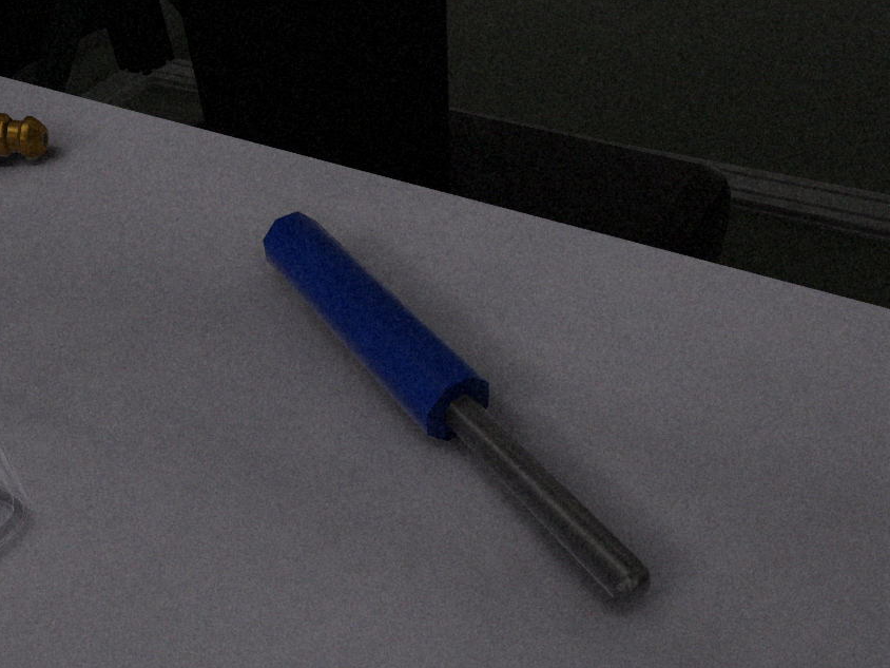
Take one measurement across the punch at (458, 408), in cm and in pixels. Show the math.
Physical size ≈ 1.5 cm
Endpoints: (430, 436), (487, 380)
Apparent size = √((487 - 430)² + (436 - 380)²) = 80 px
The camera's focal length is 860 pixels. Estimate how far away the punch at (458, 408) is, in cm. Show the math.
Depth = focal length × physical size / apparent size = 860 × 1.5 / 80 = 16.1 cm
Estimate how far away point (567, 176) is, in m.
0.81
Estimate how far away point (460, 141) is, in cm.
88.0
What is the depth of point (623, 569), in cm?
12.6
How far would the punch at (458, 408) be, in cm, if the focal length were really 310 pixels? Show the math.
Depth = focal length × physical size / apparent size = 310 × 1.5 / 80 = 5.8 cm
